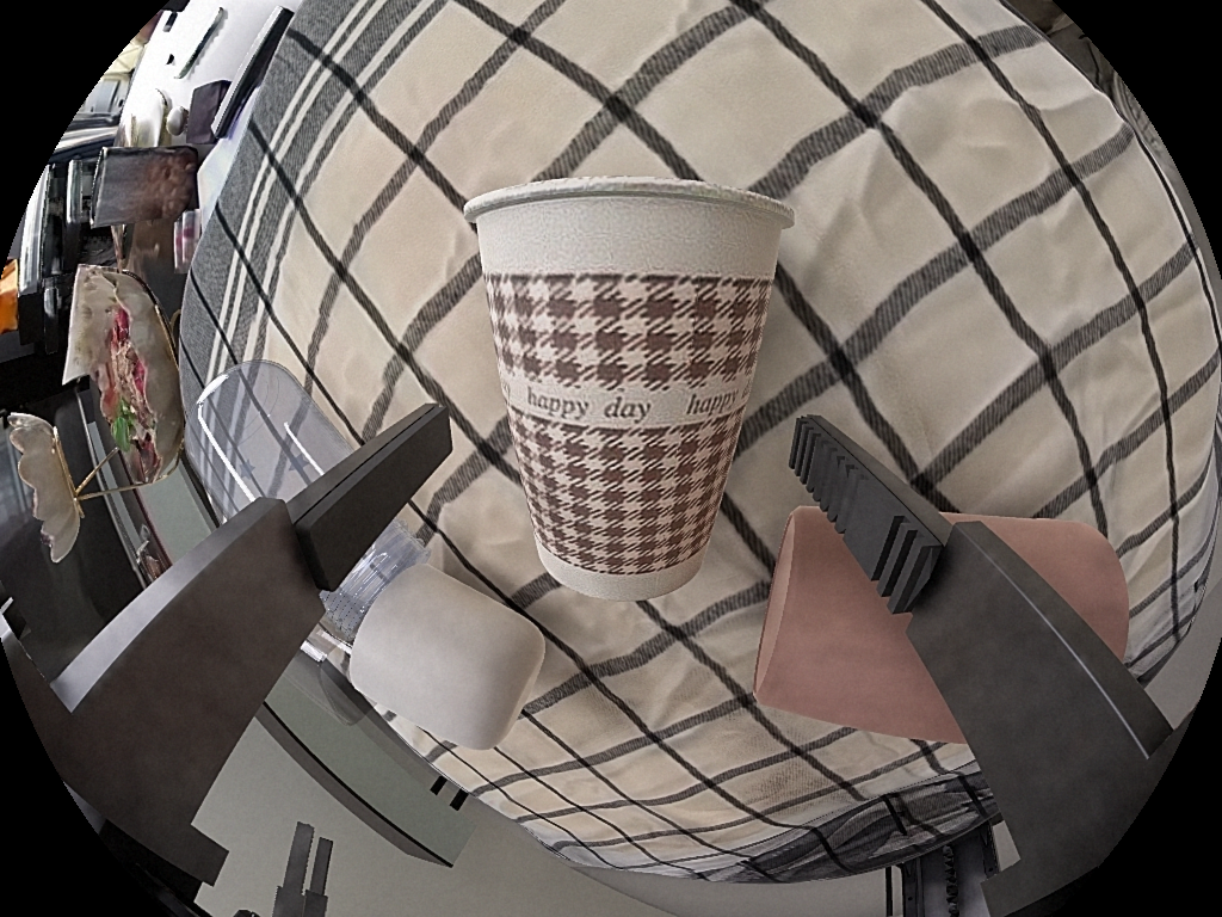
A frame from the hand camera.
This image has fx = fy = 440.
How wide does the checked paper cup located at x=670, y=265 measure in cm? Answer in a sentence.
That'd be about 5.4 cm.
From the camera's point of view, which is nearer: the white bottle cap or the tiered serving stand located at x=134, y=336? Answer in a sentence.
The white bottle cap is closest.
